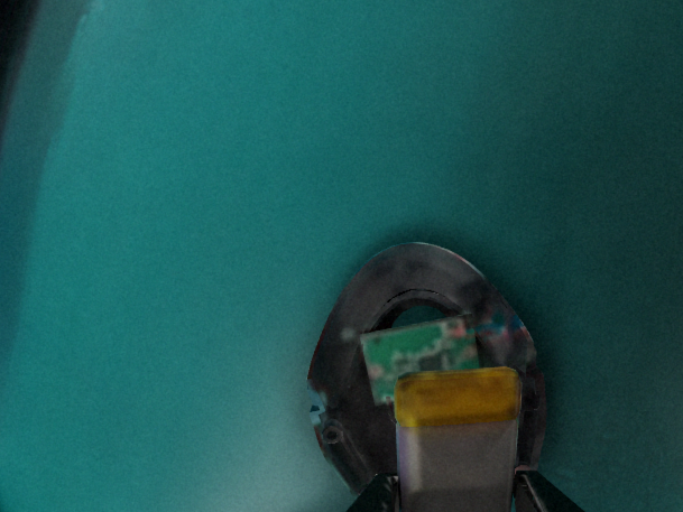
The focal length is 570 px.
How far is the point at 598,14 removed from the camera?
12.0 centimetres

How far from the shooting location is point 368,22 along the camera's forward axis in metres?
0.13

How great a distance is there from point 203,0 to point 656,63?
0.11 metres

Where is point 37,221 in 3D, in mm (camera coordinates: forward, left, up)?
(143, 84, 8)

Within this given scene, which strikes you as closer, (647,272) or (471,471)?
(471,471)

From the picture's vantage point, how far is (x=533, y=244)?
0.13 meters

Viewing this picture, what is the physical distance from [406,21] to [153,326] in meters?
0.10

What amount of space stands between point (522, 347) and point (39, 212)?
0.13m

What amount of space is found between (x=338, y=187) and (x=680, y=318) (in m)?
0.09

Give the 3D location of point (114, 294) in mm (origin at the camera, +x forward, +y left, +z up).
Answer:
(143, 59, -11)

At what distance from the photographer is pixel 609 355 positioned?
0.428 feet

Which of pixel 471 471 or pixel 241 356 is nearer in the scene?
pixel 471 471

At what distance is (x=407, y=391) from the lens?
0.09 metres

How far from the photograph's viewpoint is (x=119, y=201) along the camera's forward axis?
139mm

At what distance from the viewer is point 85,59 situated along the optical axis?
0.446 feet

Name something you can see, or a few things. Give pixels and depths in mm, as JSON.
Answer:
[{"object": "battery", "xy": [468, 511], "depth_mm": 87}]

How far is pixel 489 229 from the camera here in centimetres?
13.0
